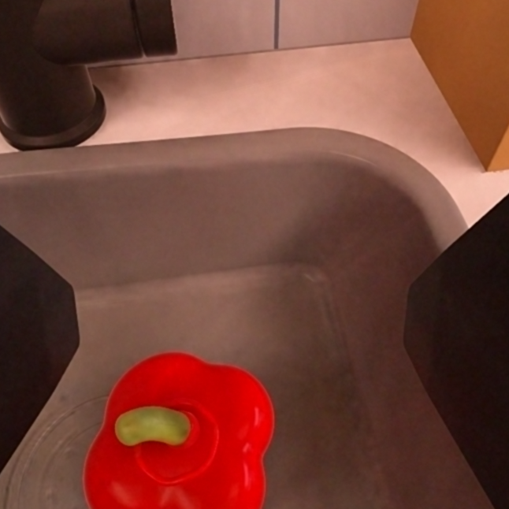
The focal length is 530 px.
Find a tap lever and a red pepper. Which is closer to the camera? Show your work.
Tap lever: pixel (156, 3), depth ~ 14.8 cm
Red pepper: pixel (199, 454), depth ~ 12.5 cm
Comparison: 12.5 < 14.8
Closer to the camera: red pepper
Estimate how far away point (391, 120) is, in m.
0.185
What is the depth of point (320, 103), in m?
0.191
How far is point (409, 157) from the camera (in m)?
0.168
